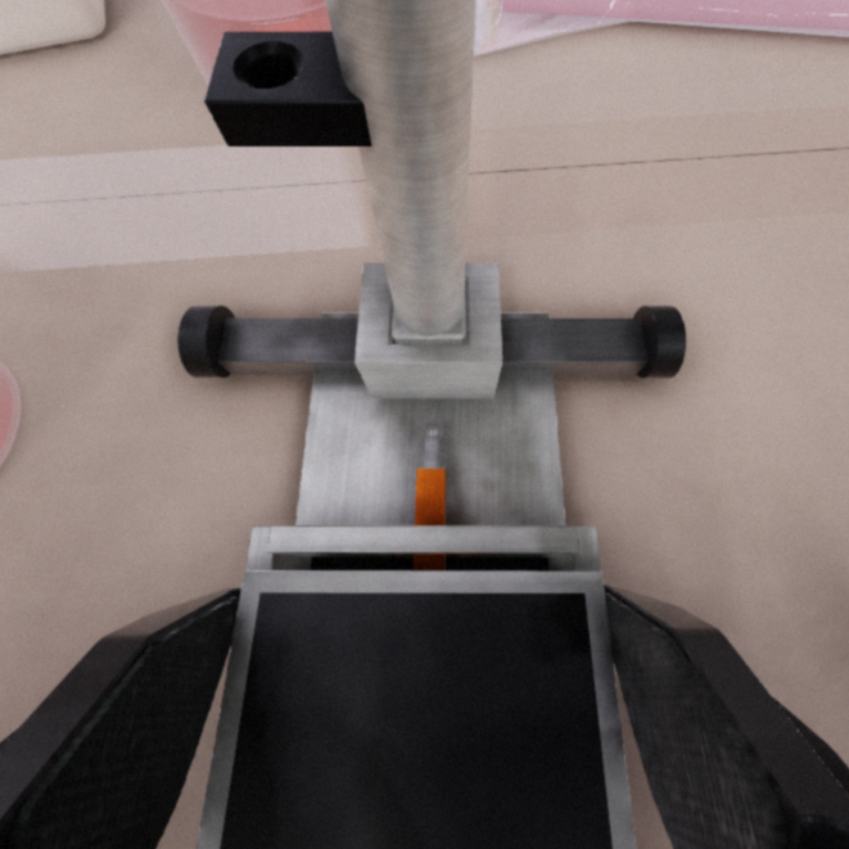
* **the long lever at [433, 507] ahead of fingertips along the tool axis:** 0.03 m
